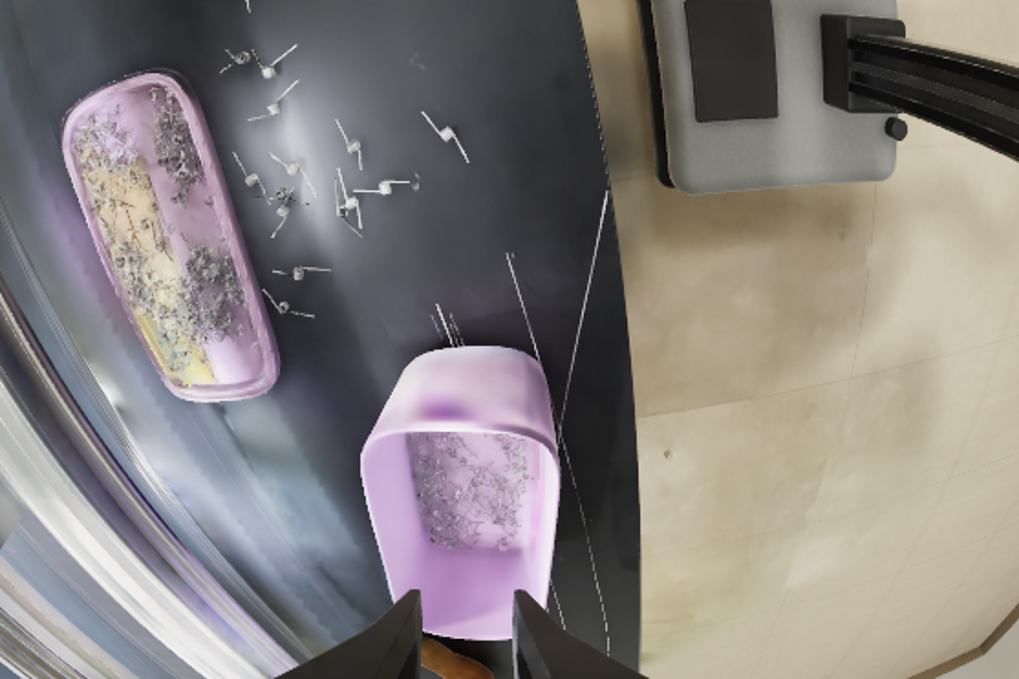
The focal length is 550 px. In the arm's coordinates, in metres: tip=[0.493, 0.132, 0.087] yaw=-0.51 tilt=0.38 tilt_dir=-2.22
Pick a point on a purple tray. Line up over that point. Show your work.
Purple tray: pixel (128, 129)
Where the gripper would land: (483, 382)
Gap right in the image ≈ -0.135 m
Gap up in the image ≈ 0.111 m
Image right, in the arm's axes = (cos(yaw), sin(yaw)) = (cos(-0.51), sin(-0.51)) = (0.873, -0.488)
Image up, in the arm's axes = (-sin(yaw), cos(yaw)) = (0.488, 0.873)
Move = gap right × image right + gap up × image up = -0.135 × (0.873, -0.488) + 0.111 × (0.488, 0.873) = (-0.064, 0.163) m
Goal = tip + move = (0.493, 0.132) + (-0.064, 0.163) = (0.429, 0.295) m
Length of the move = √((-0.064)² + 0.163²) = 0.175 m
Lined up before the move (within 0.02 m)? 0.175 ≥ 0.02, so no
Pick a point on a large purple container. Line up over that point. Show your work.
Large purple container: pixel (454, 548)
Where the gripper would land: (483, 382)
Gap right in the image ≈ -0.015 m
Gap up in the image ≈ -0.116 m
Image right, in the arm's axes = (cos(yaw), sin(yaw)) = (cos(-0.51), sin(-0.51)) = (0.873, -0.488)
Image up, in the arm's axes = (-sin(yaw), cos(yaw)) = (0.488, 0.873)
Move = gap right × image right + gap up × image up = -0.015 × (0.873, -0.488) + (-0.116) × (0.488, 0.873) = (-0.070, -0.094) m
Goal = tip + move = (0.493, 0.132) + (-0.070, -0.094) = (0.423, 0.038) m
Length of the move = √((-0.070)² + (-0.094)²) = 0.117 m
Lined up before the move (within 0.02 m)? 0.117 ≥ 0.02, so no
